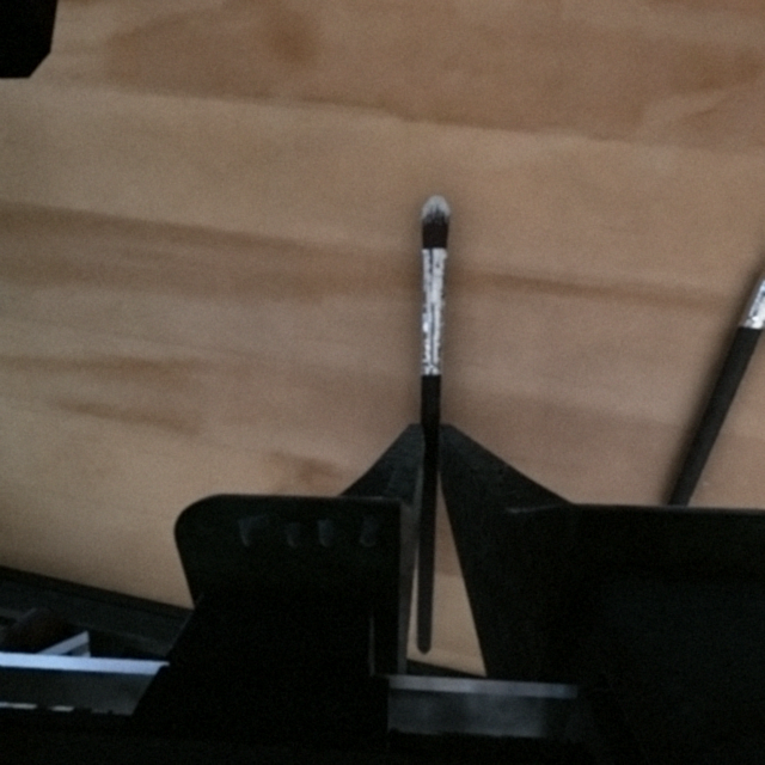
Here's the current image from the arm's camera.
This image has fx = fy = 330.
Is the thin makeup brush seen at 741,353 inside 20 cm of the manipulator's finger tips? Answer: Yes.
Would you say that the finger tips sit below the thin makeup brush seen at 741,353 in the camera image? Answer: Yes.
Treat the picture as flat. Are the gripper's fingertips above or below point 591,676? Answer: Above.
